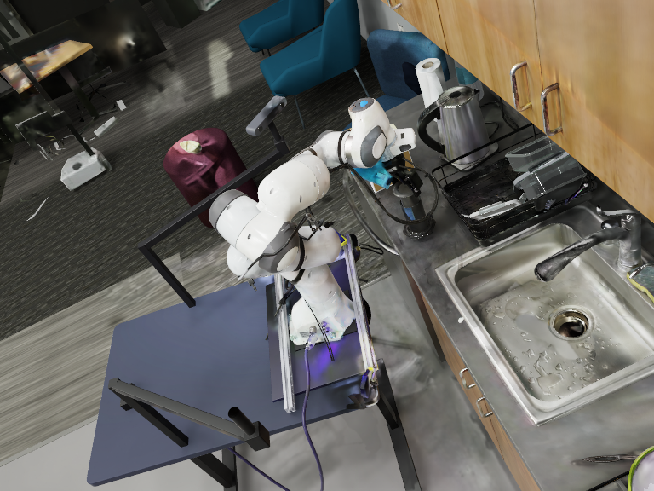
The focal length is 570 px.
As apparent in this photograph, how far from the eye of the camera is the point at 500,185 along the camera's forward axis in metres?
1.783

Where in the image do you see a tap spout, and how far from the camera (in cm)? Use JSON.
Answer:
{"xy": [553, 266], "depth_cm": 131.8}

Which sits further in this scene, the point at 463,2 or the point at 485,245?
the point at 485,245

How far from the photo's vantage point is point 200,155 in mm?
3392

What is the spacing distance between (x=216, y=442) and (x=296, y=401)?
0.853 feet

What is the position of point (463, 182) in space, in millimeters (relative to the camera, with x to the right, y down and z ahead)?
(440, -201, 1835)

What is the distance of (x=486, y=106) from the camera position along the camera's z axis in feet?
6.957

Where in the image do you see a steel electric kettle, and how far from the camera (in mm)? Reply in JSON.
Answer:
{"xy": [456, 142], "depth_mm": 1874}

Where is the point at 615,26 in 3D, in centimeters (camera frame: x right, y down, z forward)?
(39.6, -30.0, 78.3)

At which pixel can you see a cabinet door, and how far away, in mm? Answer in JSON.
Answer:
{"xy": [416, 10], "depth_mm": 1563}

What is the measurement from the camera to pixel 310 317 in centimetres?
171.0

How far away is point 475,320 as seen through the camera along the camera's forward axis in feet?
4.962

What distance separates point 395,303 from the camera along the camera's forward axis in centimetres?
276.3

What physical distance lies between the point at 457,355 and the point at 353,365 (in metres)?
0.370

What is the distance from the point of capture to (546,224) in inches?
64.88

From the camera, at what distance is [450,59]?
2958 mm

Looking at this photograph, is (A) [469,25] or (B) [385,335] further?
(B) [385,335]

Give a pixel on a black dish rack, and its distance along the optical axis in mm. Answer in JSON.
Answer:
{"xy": [475, 191], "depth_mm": 1766}

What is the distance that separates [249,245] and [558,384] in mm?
866

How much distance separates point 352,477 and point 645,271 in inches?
54.30

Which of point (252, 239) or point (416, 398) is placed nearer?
point (252, 239)

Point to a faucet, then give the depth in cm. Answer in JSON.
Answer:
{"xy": [632, 219], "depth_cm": 133.7}
